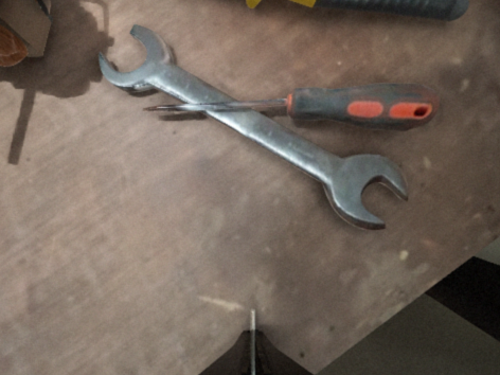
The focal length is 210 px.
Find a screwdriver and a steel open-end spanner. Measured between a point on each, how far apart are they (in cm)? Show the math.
Screwdriver: at (403, 97), depth ≈ 11.9 cm
Steel open-end spanner: at (337, 177), depth ≈ 14.0 cm
Offset in the image plane ≈ 5.4 cm
Depth offset = 14.0 - 11.9 = 2.1 cm
Straight-line distance = sqrt(offset in the image plane^2 + depth offset^2) = sqrt(5.4^2 + 2.1^2) = 5.8 cm
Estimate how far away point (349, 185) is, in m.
0.14
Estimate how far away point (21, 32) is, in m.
0.12
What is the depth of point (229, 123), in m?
0.14
